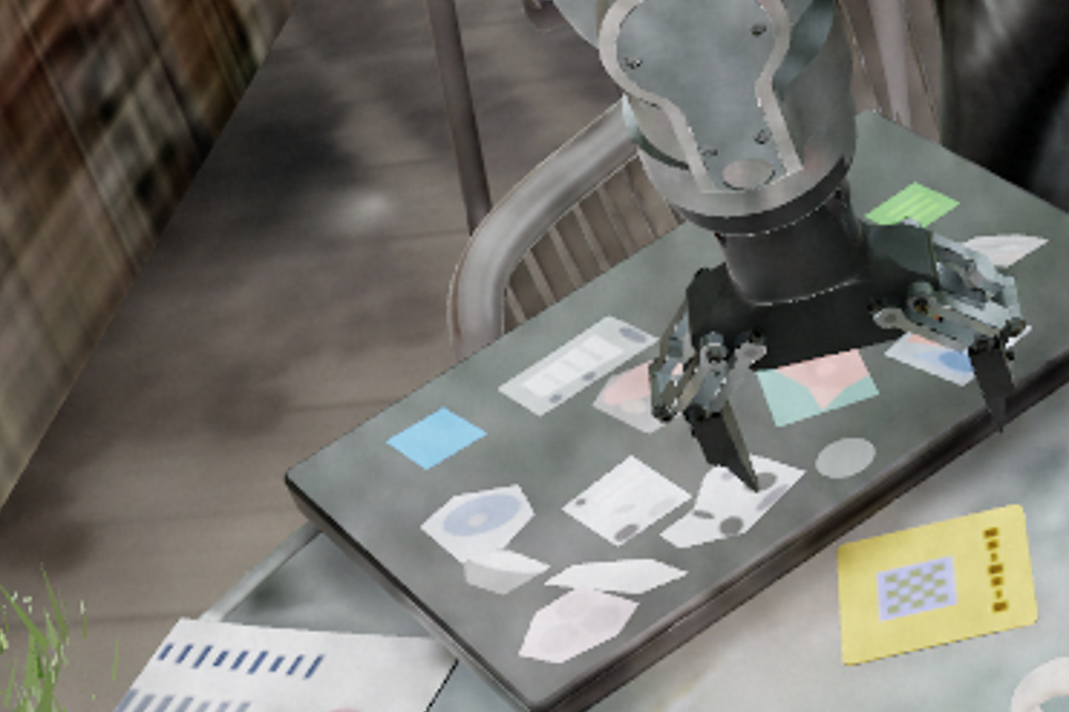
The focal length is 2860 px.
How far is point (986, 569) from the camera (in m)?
1.19
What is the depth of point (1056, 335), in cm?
125.8
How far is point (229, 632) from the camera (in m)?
1.29
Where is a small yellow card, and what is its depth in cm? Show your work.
Location: (920, 595)
Opposite edges: (839, 606), (1030, 563)
Size in the image = √((1030 - 839)² + (606 - 563)²) = 196 px
Actual size ≈ 8.2 cm
Distance = focal length × actual size / size in the image = 2860 × 8.2 / 196 = 119.7 cm
